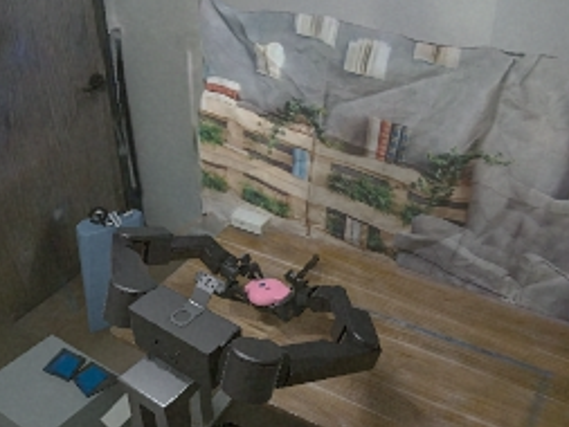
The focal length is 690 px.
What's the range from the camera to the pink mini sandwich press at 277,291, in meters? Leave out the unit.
2.2
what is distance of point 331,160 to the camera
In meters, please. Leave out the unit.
2.3
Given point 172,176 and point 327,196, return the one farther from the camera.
point 172,176
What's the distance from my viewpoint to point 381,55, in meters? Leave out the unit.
2.0
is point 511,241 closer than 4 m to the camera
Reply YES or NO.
YES
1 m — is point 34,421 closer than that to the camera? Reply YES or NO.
NO
